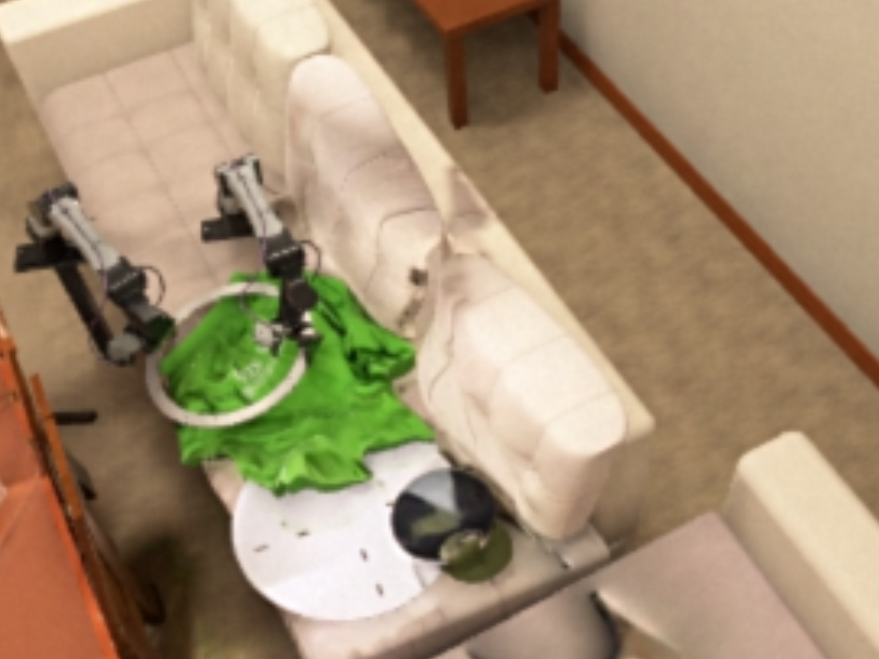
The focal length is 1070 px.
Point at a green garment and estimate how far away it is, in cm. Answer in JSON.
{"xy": [300, 443], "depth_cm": 234.9}
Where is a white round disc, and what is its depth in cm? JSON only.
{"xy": [303, 585], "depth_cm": 216.9}
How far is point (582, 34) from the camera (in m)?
3.65
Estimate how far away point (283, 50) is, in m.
2.59
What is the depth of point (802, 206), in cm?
294.0
